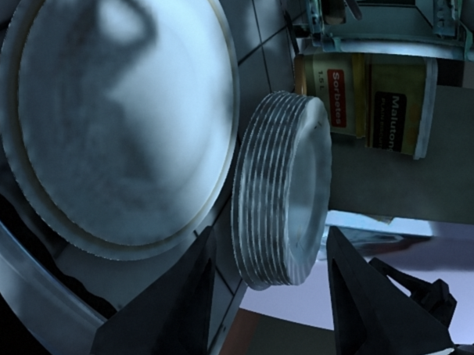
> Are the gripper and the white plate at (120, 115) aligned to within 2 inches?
nope
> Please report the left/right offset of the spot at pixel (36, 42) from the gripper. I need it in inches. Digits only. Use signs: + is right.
-3.8
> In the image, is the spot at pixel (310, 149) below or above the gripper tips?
above
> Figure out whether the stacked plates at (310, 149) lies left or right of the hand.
right
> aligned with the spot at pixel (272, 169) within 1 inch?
nope
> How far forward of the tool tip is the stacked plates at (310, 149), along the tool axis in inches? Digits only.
9.4
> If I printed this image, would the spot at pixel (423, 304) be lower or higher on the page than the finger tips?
lower
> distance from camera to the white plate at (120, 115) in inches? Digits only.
5.7
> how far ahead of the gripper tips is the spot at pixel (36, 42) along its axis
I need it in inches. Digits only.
0.3
